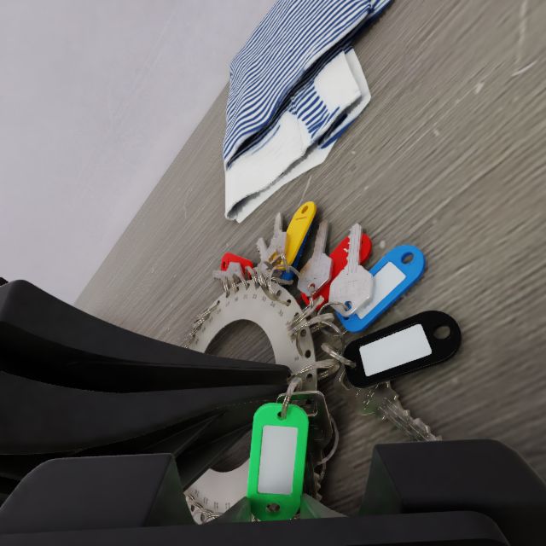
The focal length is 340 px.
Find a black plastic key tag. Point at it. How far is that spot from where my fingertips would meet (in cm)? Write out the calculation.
Where the fingertips would meet: at (272, 505), depth ≈ 14.0 cm
Black plastic key tag: at (408, 346), depth ≈ 13.8 cm
Ahead = object depth − fingertip depth = 13.8 − 14.0 = -0.2 cm
Right of the fingertips ≈ 5.5 cm
Down from the fingertips ≈ -6.6 cm
Straight-line distance = √(ahead² + right² + down²) = √((-0.2)² + 5.5² + (-6.6)²) = 8.6 cm
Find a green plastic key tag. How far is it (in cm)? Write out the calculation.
Location: (271, 440)
Opposite edges: (250, 460), (304, 465)
Size in the image = √((304 − 250)² + (465 − 460)²) = 54 px
Real size ≈ 2.2 cm
Depth = focal length × real size / size in the image = 340 × 2.2 / 54 = 13.9 cm
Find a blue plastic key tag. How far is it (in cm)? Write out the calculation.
Location: (390, 284)
Opposite edges: (343, 325), (419, 249)
Size in the image = √((419 − 343)² + (325 − 249)²) = 107 px
Real size ≈ 4.9 cm
Depth = focal length × real size / size in the image = 340 × 4.9 / 107 = 15.6 cm
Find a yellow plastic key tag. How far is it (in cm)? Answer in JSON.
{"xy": [299, 230], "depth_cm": 21.3}
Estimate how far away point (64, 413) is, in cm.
10.5
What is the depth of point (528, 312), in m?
0.117
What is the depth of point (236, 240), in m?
0.292
